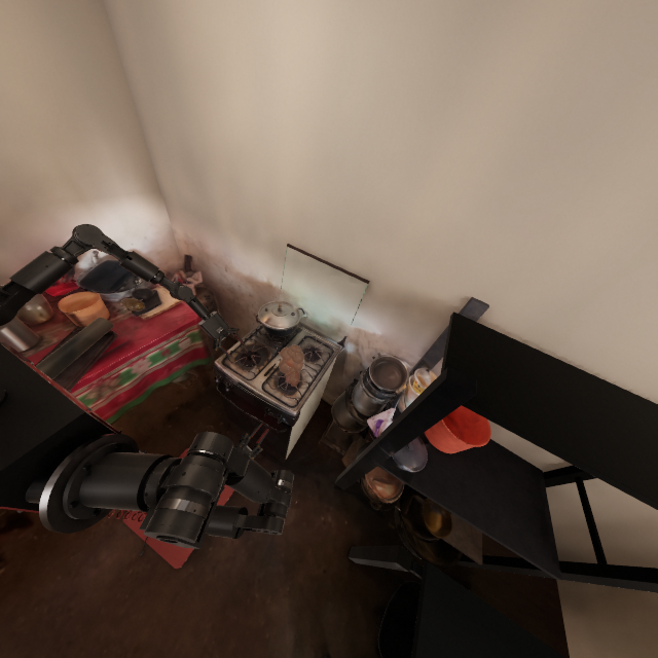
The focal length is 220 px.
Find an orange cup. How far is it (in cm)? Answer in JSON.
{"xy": [78, 303], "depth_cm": 129.2}
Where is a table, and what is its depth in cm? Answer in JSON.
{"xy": [140, 384], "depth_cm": 136.5}
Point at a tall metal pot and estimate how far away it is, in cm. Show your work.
Position in the image: (367, 403)
Opposite edges: (355, 384), (384, 407)
Size in pixels = sqrt((384 - 355)**2 + (407 - 384)**2) = 37 px
True size ~ 21.7 cm
Distance = focal length * true size / size in pixels = 220 * 21.7 / 37 = 129.0 cm
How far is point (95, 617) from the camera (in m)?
1.126
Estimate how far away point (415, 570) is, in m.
0.902
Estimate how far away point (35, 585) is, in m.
1.155
